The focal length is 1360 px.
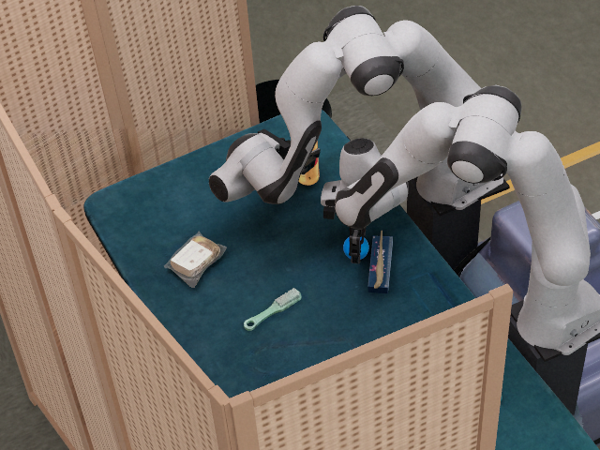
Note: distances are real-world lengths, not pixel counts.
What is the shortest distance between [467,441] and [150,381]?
55.6 cm

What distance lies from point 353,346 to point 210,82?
39.41 inches

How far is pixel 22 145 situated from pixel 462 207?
1.442m

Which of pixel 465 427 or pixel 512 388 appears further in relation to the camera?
pixel 512 388

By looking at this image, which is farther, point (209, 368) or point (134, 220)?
point (134, 220)

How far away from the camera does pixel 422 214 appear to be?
3516mm

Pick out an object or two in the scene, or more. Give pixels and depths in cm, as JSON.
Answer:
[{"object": "blue patterned box", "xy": [386, 257], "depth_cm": 331.5}, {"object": "clear plastic package", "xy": [184, 265], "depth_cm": 331.4}]

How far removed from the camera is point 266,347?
3188mm

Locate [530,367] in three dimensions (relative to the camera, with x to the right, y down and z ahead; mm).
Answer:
(527, 328, 3116)

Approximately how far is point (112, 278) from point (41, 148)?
4.631ft

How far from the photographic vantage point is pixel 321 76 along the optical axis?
295.7cm

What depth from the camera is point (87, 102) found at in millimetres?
3447

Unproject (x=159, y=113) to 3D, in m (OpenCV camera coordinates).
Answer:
(-0.382, -0.303, 3.692)

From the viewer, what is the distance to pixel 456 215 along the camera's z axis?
11.433 feet

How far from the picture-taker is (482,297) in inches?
80.29

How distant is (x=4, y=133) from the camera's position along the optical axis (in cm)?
246.8

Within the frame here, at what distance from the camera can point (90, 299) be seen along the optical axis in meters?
2.334

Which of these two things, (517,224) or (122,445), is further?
(517,224)
